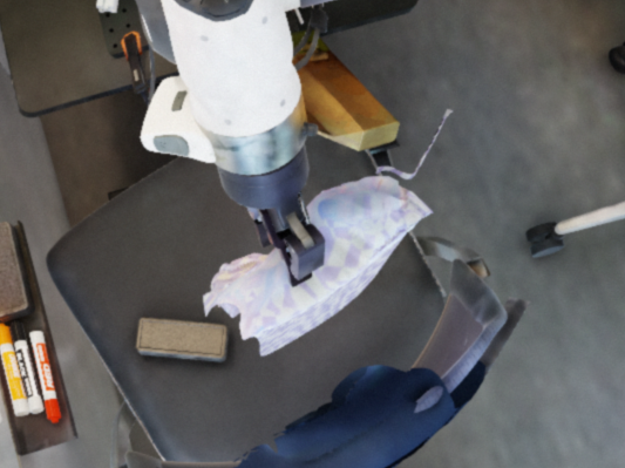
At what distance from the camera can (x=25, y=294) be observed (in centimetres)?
167.7

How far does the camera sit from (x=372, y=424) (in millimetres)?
1374

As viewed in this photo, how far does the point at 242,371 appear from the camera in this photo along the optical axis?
71.38 inches

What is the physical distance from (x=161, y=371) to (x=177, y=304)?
3.95 inches

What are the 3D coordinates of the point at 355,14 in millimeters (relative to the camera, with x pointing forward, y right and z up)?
(1831, 63, 318)

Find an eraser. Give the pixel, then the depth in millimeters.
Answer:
(6,298), 1678 millimeters

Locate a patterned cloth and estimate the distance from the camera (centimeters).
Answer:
[264, 294], 115.0 centimeters

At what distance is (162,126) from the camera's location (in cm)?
100.2

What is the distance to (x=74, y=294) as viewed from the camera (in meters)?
1.854

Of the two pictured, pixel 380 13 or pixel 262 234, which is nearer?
pixel 262 234

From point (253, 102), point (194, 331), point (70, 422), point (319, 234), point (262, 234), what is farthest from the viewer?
point (194, 331)

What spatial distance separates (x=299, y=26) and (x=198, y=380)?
0.531 meters

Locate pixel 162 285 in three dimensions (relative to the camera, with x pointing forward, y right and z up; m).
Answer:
(1.848, -0.219, -0.075)

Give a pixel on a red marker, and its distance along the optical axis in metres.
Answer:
[47, 375], 1.662 metres

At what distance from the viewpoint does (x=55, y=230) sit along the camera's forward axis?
247.4cm

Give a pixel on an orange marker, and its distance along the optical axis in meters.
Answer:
(11, 374), 1.665 meters

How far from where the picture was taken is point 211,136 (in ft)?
3.188

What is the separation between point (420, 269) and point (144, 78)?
48.1 cm

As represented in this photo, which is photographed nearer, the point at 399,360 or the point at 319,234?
the point at 319,234

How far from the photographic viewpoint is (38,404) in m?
1.652

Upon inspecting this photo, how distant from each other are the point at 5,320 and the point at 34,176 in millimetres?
782
